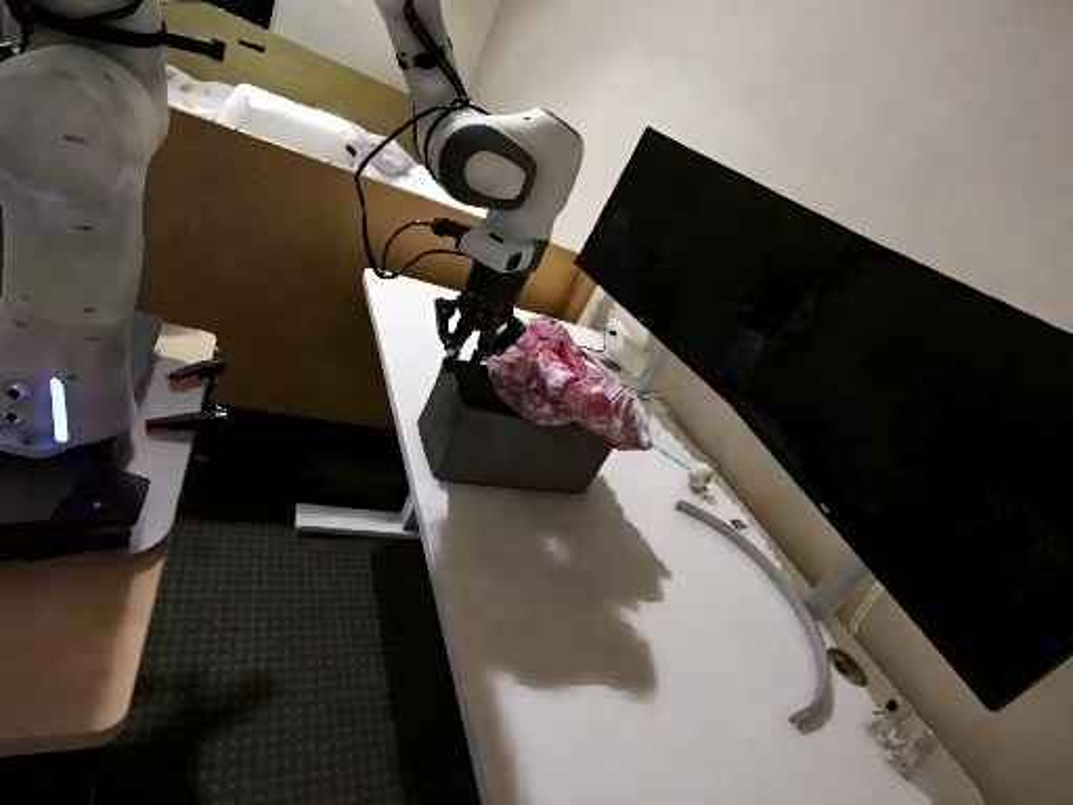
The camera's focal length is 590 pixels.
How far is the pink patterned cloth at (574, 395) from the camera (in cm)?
89.9
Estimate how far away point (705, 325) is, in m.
1.197
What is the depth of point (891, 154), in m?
1.105
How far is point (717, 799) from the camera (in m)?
0.627
